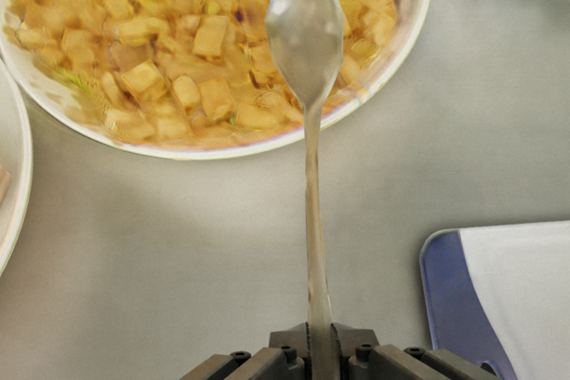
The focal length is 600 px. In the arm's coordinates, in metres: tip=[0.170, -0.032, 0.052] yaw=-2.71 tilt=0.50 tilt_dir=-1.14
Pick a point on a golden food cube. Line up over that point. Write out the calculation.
Golden food cube: pixel (140, 78)
Where the gripper would land: (316, 359)
Gap right in the image ~ -0.088 m
Gap up in the image ~ 0.142 m
Image right, in the arm's axes = (cos(yaw), sin(yaw)) = (cos(-2.71), sin(-2.71)) = (-0.908, -0.418)
Image up, in the arm's axes = (-sin(yaw), cos(yaw)) = (0.418, -0.908)
Move = gap right * image right + gap up * image up = -0.088 * (-0.908, -0.418) + 0.142 * (0.418, -0.908) = (0.139, -0.092) m
Target = tip + move = (0.170, -0.032) + (0.139, -0.092) = (0.309, -0.124) m
Length of the move = sqrt(0.139**2 + (-0.092)**2) = 0.167 m
Lined up before moving (within 0.02 m)? 0.167 >= 0.02, so no
